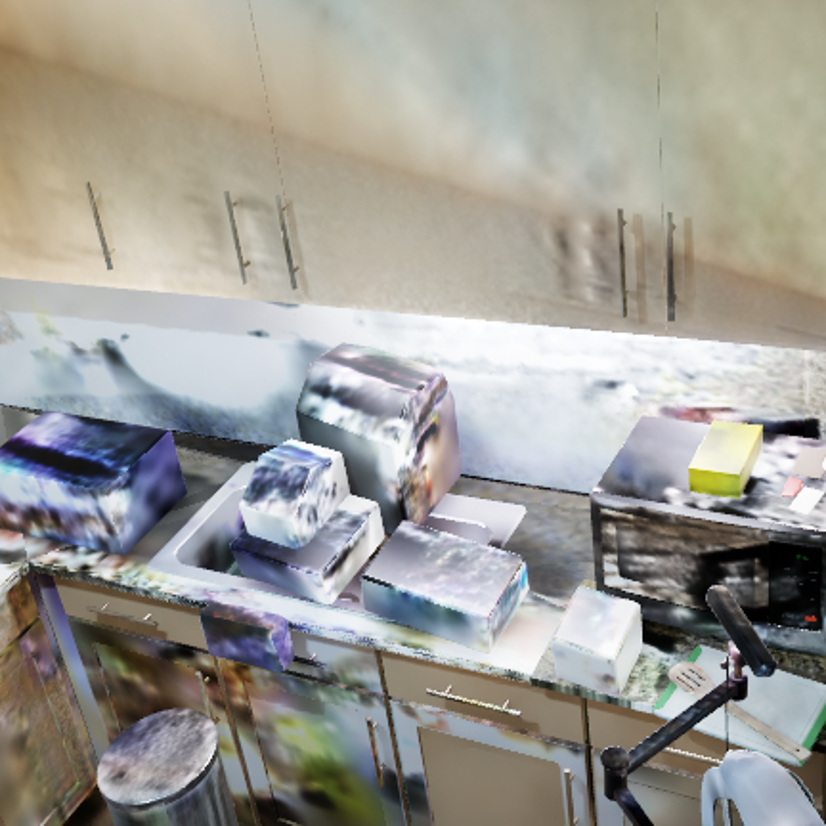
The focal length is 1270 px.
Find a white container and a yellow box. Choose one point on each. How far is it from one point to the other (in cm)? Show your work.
White container: at (589, 635), depth ~ 231.7 cm
Yellow box: at (740, 442), depth ~ 235.6 cm
Gap across the image ~ 45.3 cm
Depth gap = 235.6 - 231.7 = 3.9 cm
Straight-line distance = sqrt(gap across the image**2 + depth gap**2) = sqrt(45.3**2 + 3.9**2) = 45.5 cm
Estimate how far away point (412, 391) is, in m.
2.704
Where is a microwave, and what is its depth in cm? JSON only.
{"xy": [702, 540], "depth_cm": 229.2}
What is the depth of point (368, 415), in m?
2.718
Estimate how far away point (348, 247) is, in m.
2.466
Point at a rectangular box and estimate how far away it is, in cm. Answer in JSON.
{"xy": [119, 501], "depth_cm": 290.3}
